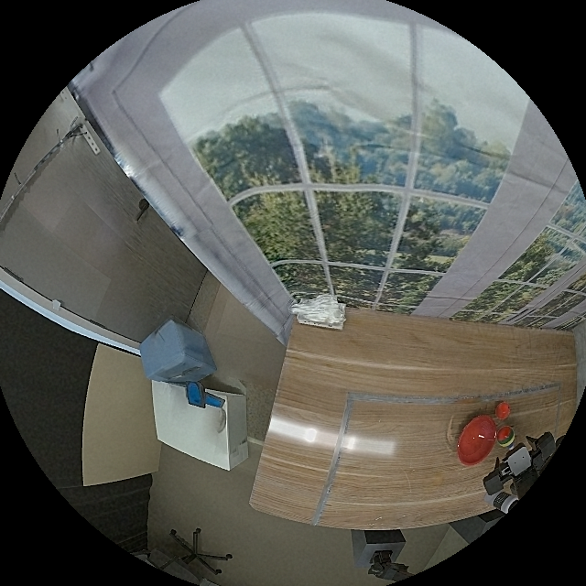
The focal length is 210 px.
The estimated depth of the white box at (217, 436) from the camera is 101.6cm.
From the camera's viewpoint, the farther of the blue bin at (164, 360) and the red bowl at (480, 428) is the blue bin.
Measured from the camera, the farther of point (113, 366) and point (317, 474) is point (113, 366).
